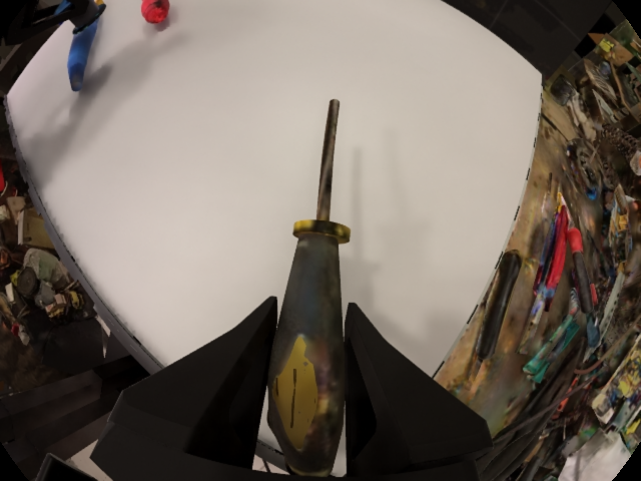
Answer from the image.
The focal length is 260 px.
At what distance from the camera does the red cutter at 548,279 appear? Round it.
20 cm
At what distance from the camera does the green handled pliers at 539,363 appear? Round it.
18 cm
At what distance from the camera does the long grey edge strip at 65,256 appear? Round it.
15 cm
At what distance from the camera does the black tool handle at 498,306 appear? Round it.
19 cm
At what distance from the camera does the spot at pixel 29,224 appear? Round it.
68 cm
